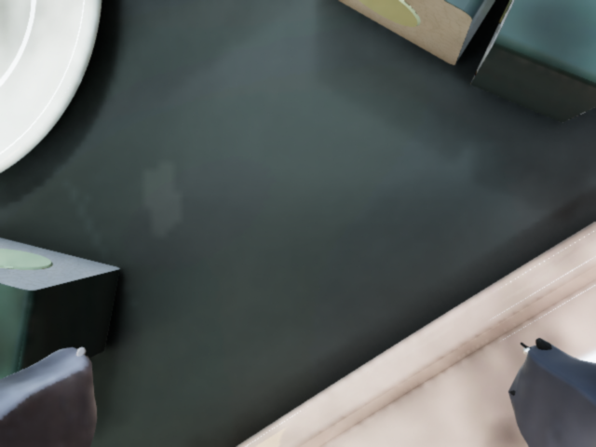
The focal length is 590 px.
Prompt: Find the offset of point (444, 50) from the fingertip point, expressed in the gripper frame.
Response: 3 centimeters to the right; 4 centimeters up; 6 centimeters forward

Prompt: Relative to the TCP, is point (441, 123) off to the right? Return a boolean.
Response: true

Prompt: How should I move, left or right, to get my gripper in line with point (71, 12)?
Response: left

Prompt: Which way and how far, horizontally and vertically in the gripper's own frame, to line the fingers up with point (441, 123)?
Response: 3 centimeters to the right; 2 centimeters up

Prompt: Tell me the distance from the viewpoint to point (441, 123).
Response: roughly 13 centimeters

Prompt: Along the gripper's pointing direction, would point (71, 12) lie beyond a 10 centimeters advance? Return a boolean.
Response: false

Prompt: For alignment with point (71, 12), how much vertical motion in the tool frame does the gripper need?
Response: 4 centimeters up

